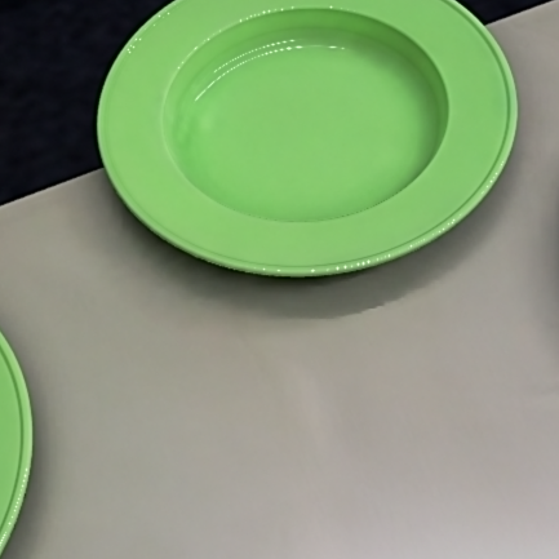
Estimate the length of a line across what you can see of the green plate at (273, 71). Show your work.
Physical span ≈ 12.6 cm
Edges: (96, 118), (517, 118)
Apparent span = 517 − 96 = 421 px
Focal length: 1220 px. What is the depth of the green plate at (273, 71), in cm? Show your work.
Depth = focal length × physical span ÷ apparent span = 1220 × 12.6 ÷ 421 = 36.5 cm
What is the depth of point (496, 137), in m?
0.36
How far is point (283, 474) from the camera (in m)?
0.32
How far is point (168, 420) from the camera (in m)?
0.33
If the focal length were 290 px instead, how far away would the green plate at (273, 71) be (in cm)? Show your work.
Depth = focal length × physical span ÷ apparent span = 290 × 12.6 ÷ 421 = 8.7 cm
